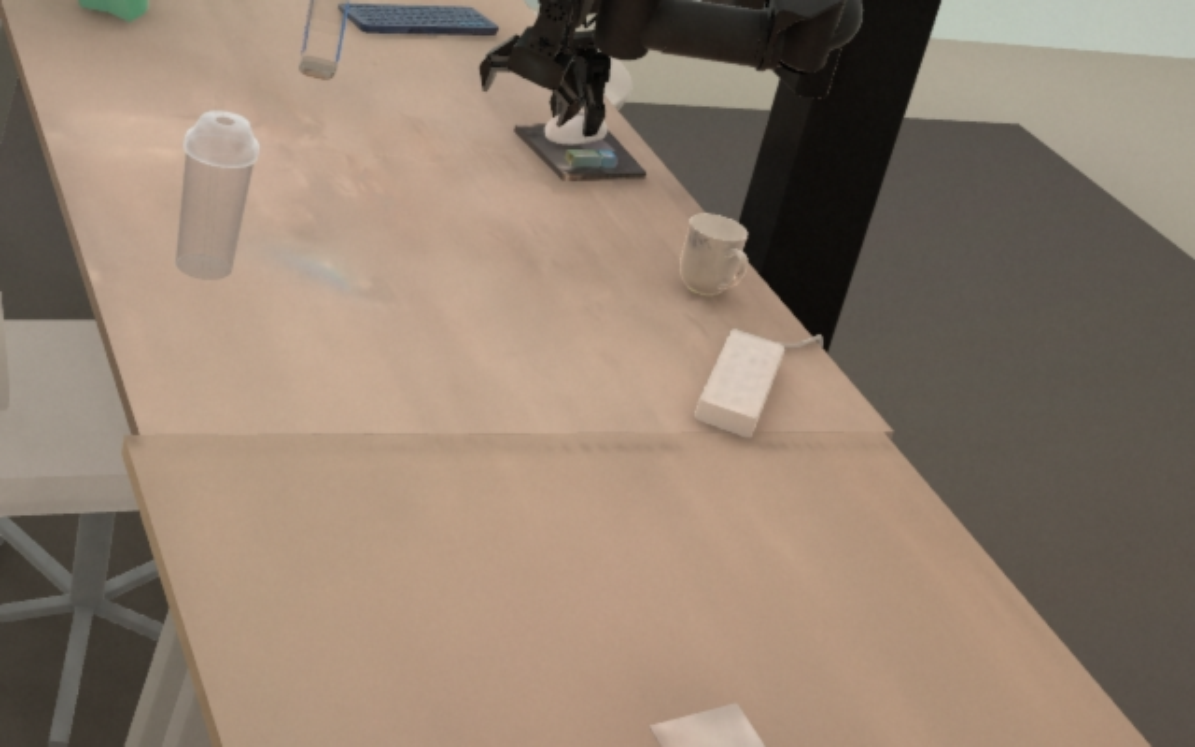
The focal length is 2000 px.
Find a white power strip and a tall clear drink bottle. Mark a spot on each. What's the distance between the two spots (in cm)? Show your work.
White power strip: at (734, 411), depth ≈ 253.1 cm
Tall clear drink bottle: at (200, 251), depth ≈ 255.4 cm
Gap in the image plane ≈ 71.2 cm
Depth gap = 255.4 − 253.1 = 2.3 cm
Distance = √(gap in the image plane² + depth gap²) = √(71.2² + 2.3²) = 71.2 cm
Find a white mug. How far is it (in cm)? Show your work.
Location: (702, 249)
Opposite edges: (711, 294), (715, 214)
Size in the image = √((715 − 711)² + (294 − 214)²) = 80 px
Physical size ≈ 12.1 cm
Distance = focal length × physical size / size in the image = 2000 × 12.1 / 80 = 302.5 cm
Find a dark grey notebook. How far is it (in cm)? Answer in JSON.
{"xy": [555, 157], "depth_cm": 317.1}
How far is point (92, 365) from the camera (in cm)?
290.3
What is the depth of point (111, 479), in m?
2.673
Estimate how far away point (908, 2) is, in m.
3.232
